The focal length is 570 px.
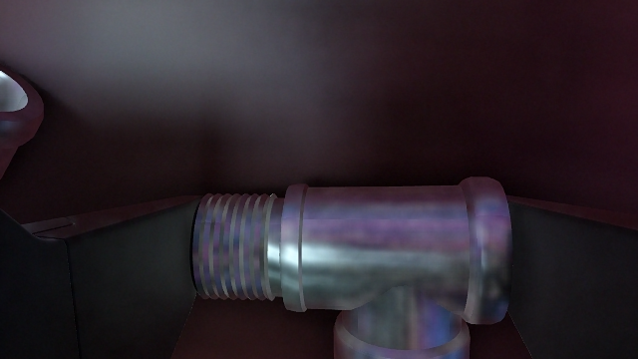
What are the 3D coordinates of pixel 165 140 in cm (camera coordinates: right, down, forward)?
(-3.0, -0.8, 11.3)

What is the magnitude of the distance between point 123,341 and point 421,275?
0.05 metres

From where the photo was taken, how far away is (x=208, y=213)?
0.326ft

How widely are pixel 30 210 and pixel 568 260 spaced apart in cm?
10.1

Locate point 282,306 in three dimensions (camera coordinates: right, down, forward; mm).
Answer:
(-8, 27, 121)

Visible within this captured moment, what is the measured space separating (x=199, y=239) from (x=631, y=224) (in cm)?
6.5

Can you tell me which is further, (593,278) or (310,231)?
(310,231)

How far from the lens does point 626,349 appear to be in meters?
0.07

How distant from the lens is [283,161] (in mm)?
113

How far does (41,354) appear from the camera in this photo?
0.06 meters

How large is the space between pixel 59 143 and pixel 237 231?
4.4 cm

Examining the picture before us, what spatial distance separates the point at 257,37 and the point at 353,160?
0.097ft

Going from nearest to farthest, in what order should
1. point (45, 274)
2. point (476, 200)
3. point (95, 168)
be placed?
point (45, 274) → point (476, 200) → point (95, 168)

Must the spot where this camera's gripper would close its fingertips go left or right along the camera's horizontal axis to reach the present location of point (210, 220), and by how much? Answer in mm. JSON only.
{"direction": "left", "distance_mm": 22}

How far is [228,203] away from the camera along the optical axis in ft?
0.33

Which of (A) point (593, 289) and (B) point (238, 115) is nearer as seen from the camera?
(A) point (593, 289)

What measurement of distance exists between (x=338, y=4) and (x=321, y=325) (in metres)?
0.07

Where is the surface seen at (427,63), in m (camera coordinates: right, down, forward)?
(0.020, -0.022, 0.108)

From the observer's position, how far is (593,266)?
0.07 metres

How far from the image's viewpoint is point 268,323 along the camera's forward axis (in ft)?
0.40

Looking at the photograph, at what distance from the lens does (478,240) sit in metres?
0.09

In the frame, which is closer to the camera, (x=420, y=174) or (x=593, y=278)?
(x=593, y=278)

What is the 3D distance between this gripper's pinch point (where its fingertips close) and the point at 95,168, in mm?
49

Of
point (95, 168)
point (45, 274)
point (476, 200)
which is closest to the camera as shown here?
point (45, 274)

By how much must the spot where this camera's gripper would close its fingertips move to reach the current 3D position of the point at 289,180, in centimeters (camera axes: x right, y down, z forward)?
(-0.9, -0.9, 0.1)

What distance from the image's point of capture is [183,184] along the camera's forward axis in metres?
0.12

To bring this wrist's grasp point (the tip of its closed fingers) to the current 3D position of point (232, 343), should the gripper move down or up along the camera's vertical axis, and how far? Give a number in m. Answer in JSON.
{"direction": "down", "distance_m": 0.026}
